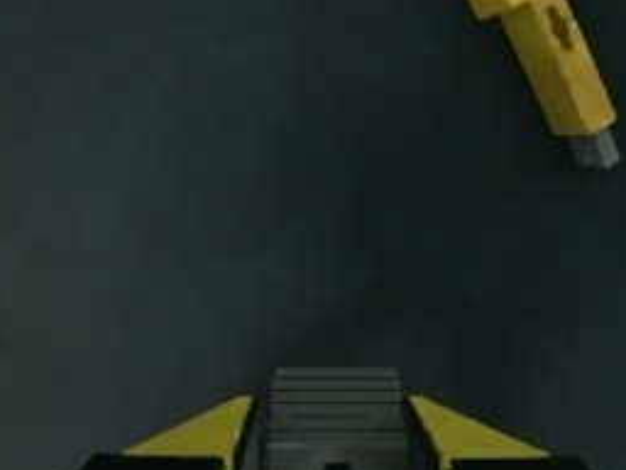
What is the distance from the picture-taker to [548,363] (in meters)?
0.231

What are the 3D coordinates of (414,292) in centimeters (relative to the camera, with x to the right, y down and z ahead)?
(3.4, 1.9, 21.3)

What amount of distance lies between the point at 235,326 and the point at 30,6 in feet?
0.393

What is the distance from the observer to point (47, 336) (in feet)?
0.612

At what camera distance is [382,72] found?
20.1cm

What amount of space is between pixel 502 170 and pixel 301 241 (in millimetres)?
75

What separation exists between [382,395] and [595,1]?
183 mm

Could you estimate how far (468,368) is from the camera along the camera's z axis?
8.75 inches

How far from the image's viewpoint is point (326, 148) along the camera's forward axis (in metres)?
0.200

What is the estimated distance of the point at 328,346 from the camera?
0.209 meters

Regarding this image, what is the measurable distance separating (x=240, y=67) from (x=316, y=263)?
6.6 cm

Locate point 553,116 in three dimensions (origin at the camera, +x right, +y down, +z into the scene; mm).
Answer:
(84, -43, 211)

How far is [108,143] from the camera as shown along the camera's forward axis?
184mm

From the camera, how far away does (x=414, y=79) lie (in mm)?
204

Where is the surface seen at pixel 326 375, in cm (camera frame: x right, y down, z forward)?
(0.3, 2.7, 12.1)

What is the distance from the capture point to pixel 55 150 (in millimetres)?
181
